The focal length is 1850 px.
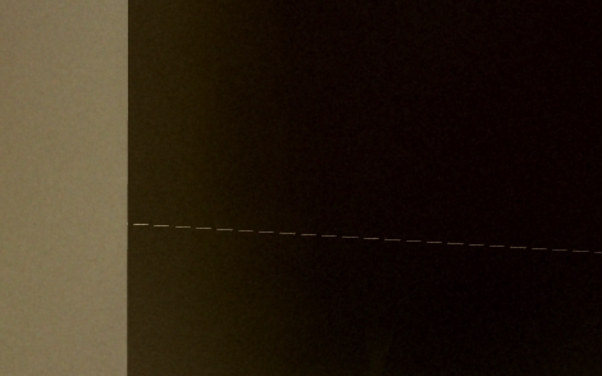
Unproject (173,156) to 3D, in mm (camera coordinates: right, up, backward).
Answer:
(-53, 13, -771)

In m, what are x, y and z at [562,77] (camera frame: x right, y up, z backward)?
(0.106, 0.045, -0.745)

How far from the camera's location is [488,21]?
741mm

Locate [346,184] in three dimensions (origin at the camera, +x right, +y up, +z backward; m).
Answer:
(0.019, 0.001, -0.768)

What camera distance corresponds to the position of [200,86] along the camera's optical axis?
76.1cm

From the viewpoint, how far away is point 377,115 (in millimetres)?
757

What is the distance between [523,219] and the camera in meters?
0.765

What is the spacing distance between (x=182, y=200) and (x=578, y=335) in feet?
0.578

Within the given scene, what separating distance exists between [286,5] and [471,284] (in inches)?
5.56

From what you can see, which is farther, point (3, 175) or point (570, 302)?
point (570, 302)

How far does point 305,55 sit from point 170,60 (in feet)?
0.182

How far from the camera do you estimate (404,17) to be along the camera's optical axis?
0.744 m

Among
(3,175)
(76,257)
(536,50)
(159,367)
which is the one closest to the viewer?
(3,175)

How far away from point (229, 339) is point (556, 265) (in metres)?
0.143

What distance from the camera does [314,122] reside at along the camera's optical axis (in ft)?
2.496

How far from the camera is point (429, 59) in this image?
74.8cm

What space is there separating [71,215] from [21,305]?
0.075 m

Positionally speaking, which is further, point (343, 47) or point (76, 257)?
point (343, 47)

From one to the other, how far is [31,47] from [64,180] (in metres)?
0.075

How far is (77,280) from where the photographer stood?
0.684 m

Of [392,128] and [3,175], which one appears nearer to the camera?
[3,175]

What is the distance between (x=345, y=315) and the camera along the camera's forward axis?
78.6 cm

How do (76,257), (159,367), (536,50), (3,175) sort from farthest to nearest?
(159,367)
(536,50)
(76,257)
(3,175)
